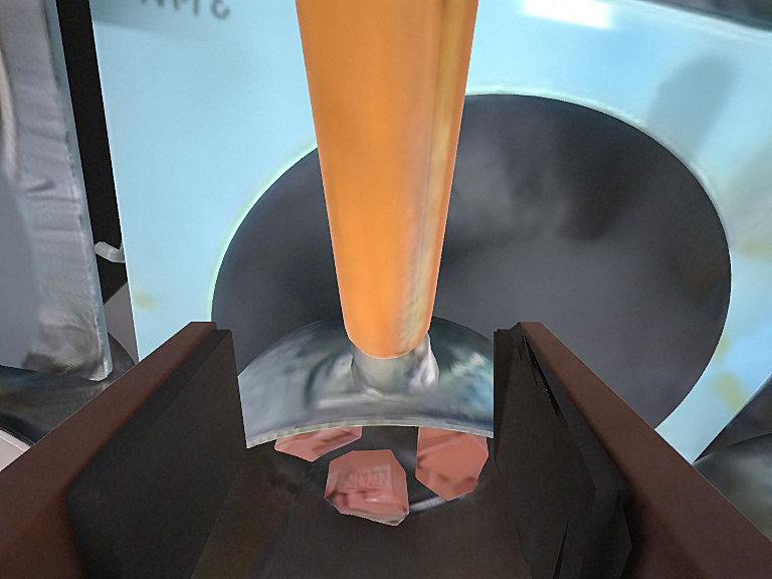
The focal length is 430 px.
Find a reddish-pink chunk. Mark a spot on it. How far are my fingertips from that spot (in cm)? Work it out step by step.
Where the fingertips would meet: pixel (367, 392), depth ≈ 7.6 cm
Reddish-pink chunk: pixel (371, 475), depth ≈ 23.6 cm
Forward = object depth - fingertip depth = 23.6 - 7.6 = 16.0 cm
Right of the fingertips ≈ -0.5 cm
Down from the fingertips ≈ 8.4 cm
Distance = sqrt(forward^2 + right^2 + down^2) = sqrt(16.0^2 + (-0.5)^2 + 8.4^2) = 18.1 cm
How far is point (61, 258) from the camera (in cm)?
19.4
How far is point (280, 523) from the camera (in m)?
0.244
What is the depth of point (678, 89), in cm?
15.3
